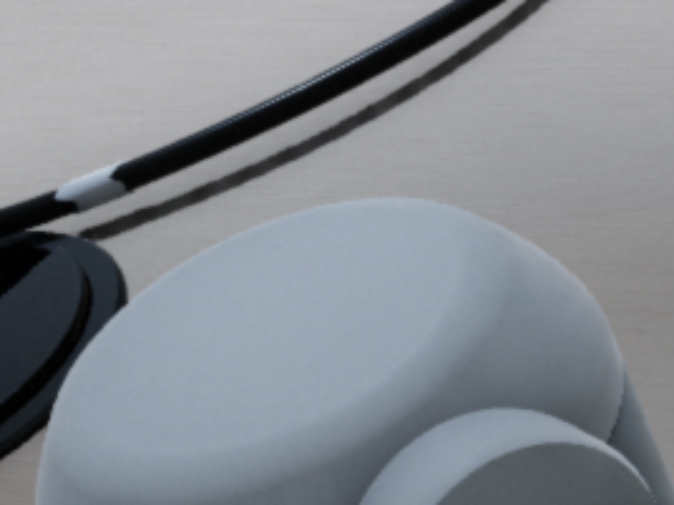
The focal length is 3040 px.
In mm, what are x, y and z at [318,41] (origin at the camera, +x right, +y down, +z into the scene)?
(-4, -40, 578)

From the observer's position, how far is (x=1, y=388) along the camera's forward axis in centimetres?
50.1

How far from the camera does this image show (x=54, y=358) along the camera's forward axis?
1.656ft

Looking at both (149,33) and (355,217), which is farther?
(149,33)

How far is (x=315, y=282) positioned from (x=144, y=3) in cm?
31.1

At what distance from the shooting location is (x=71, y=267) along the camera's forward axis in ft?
1.73

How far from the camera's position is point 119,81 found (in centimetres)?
59.9

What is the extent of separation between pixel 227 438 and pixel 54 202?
0.810 ft

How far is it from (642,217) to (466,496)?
0.19 m

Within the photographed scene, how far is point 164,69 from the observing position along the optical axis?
59.5 cm

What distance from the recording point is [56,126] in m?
0.59

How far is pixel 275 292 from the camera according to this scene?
325 millimetres

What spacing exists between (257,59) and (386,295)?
0.890 feet

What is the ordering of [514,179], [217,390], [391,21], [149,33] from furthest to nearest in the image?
[149,33] > [391,21] > [514,179] > [217,390]

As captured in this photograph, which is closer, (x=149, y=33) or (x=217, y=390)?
(x=217, y=390)

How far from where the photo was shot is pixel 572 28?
0.54 meters

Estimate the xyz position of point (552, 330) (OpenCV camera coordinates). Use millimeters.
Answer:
(22, 8, 311)
